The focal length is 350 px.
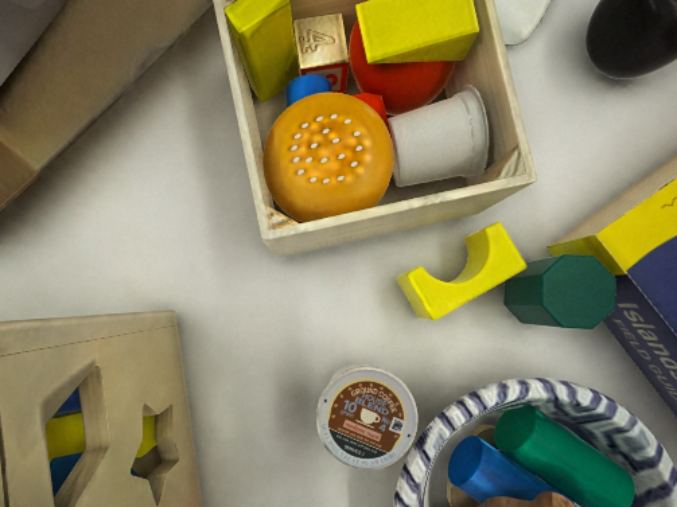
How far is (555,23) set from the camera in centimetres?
25.2

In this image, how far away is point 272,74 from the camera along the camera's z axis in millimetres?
213

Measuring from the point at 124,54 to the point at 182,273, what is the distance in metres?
0.127

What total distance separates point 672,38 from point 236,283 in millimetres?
276

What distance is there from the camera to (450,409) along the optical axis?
178mm

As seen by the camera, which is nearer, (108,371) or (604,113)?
(108,371)

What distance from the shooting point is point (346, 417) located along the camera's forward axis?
0.166 metres

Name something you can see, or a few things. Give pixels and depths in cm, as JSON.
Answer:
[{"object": "small cup", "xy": [365, 431], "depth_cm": 16.5}, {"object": "dark green block", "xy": [530, 300], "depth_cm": 19.5}, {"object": "orange round toy", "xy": [319, 166], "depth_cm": 18.1}, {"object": "long yellow block", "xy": [416, 36], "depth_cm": 18.2}]

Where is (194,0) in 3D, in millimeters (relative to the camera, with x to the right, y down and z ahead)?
(-83, -141, 204)

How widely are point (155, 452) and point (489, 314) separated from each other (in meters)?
0.220

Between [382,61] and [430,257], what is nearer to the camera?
[382,61]

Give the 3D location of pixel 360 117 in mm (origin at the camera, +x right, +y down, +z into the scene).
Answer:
(9, -67, 183)

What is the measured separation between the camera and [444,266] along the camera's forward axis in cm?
22.6

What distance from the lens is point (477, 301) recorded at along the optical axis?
0.734 feet

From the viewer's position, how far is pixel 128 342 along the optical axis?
15.4 centimetres

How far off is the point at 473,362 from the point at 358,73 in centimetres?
18.3

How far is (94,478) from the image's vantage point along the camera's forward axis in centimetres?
11.5

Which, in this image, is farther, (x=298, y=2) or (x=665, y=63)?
(x=665, y=63)
